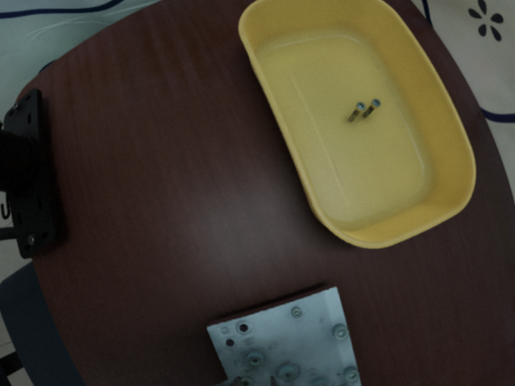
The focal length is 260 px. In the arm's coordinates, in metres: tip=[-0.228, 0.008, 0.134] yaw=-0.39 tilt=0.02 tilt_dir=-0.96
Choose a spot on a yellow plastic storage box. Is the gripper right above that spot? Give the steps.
Yellow plastic storage box: pixel (399, 175)
Going straight down, the gripper lands at: (256, 361)
Gap right in the image ≈ 0.140 m
Gap up in the image ≈ 0.161 m
Image right, in the arm's axes = (cos(yaw), sin(yaw)) = (cos(-0.39), sin(-0.39)) = (0.925, -0.380)
Image up, in the arm's axes = (-sin(yaw), cos(yaw)) = (0.380, 0.925)
Move = gap right × image right + gap up × image up = 0.140 × (0.925, -0.380) + 0.161 × (0.380, 0.925) = (0.191, 0.096) m
Target = tip + move = (-0.228, 0.008) + (0.191, 0.096) = (-0.037, 0.104) m
Length of the move = √(0.191² + 0.096²) = 0.214 m
Lined up (within 0.02 m)? 0.214 ≥ 0.02, so no
